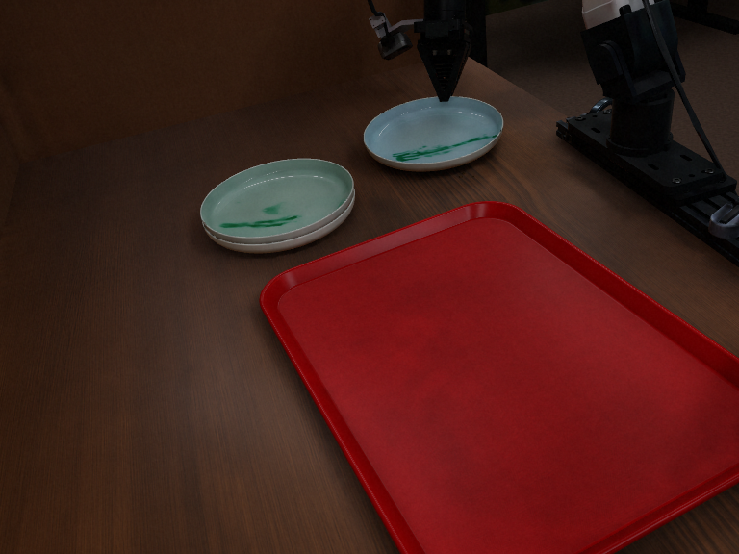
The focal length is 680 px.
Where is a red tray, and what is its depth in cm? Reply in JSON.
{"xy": [454, 351], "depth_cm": 59.4}
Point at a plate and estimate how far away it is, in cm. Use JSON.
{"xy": [453, 124], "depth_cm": 94.0}
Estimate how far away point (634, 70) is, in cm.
70.2
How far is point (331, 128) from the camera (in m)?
1.040
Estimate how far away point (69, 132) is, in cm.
109.6
